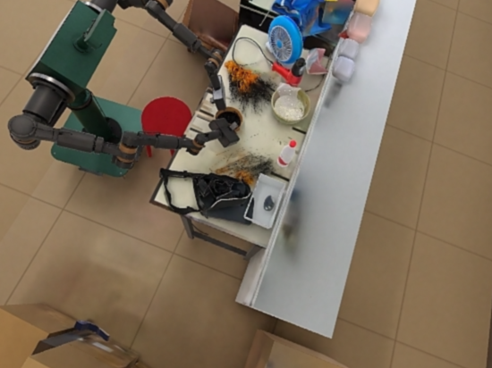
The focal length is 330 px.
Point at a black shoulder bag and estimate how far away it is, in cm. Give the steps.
Pixel: (236, 210)
Edges: (203, 215), (208, 174)
Size in pixels = sqrt((208 - 203)**2 + (215 - 174)**2) = 41 px
Real size ~ 20.2 cm
Depth = focal length * real size / size in pixels = 330 * 20.2 / 41 = 162.6 cm
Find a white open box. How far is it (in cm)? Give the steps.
Pixel: (264, 181)
Edges: (256, 224), (274, 178)
Size in pixels = sqrt((274 - 256)**2 + (224 - 178)**2) = 49 px
Real size ~ 23.7 cm
Depth = focal length * real size / size in pixels = 330 * 23.7 / 49 = 159.6 cm
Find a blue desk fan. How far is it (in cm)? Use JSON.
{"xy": [292, 47], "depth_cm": 173.0}
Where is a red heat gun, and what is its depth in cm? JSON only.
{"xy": [296, 74], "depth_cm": 169.7}
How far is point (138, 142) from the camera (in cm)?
128.5
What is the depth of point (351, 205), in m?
1.429
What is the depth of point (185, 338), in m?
2.042
